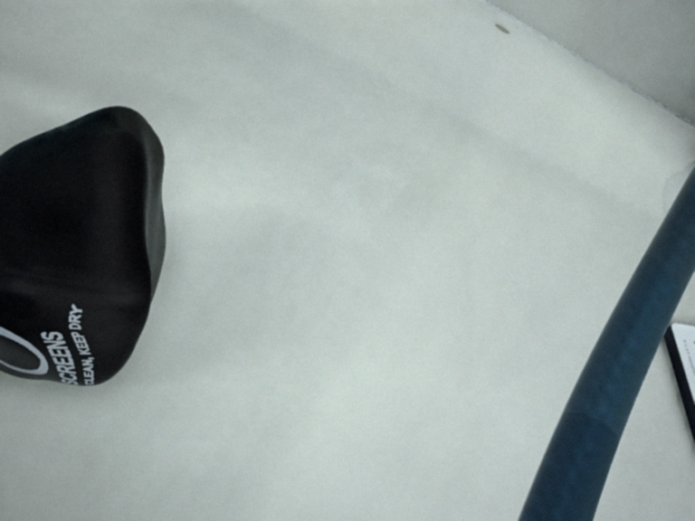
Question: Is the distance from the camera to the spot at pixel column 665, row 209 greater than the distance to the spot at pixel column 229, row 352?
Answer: yes

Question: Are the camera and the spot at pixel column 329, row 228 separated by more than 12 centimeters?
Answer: yes

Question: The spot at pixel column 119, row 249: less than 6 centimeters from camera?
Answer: no

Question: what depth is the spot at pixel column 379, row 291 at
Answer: 20.4 centimeters

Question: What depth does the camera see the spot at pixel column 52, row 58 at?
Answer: 19.2 centimeters

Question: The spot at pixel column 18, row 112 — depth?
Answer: 17.5 centimeters

